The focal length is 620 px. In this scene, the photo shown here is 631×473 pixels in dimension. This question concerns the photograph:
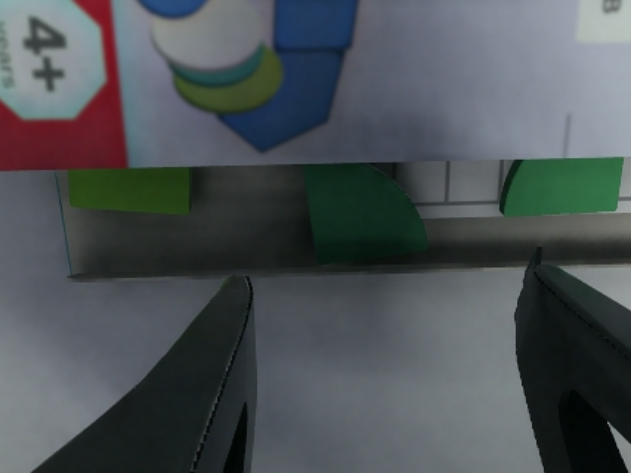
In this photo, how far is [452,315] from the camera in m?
0.153

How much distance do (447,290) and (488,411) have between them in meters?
0.037

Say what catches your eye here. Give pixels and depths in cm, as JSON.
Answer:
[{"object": "green quarter circle tile", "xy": [339, 194], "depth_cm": 13.2}]

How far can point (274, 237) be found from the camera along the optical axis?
14.4 centimetres

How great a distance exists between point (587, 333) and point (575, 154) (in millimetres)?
46

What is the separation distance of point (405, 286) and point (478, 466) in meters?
0.057

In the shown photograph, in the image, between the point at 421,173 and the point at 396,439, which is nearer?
the point at 421,173

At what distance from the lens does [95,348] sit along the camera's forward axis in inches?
5.98

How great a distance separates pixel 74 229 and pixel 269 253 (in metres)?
0.045

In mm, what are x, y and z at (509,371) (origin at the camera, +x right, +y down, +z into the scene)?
(49, 35, 158)

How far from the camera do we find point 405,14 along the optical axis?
10.1 cm

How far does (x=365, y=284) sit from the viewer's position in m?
0.149

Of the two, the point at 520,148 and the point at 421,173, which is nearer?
the point at 520,148

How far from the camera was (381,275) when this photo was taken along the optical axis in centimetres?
14.9

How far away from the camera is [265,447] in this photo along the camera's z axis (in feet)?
0.531

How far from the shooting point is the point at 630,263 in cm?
13.4

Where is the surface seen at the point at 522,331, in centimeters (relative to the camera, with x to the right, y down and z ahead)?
(3.2, 1.5, 9.4)

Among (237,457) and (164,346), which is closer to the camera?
(237,457)
